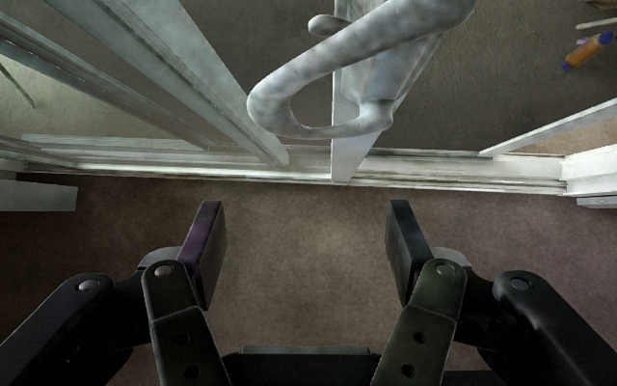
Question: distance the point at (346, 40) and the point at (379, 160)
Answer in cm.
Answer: 109.2cm.

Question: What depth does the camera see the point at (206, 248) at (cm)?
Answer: 12.1cm.

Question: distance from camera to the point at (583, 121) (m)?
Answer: 0.688m.

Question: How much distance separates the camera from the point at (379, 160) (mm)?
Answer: 1182mm.

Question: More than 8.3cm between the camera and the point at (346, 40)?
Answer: Yes.

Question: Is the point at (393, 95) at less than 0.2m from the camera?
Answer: No.

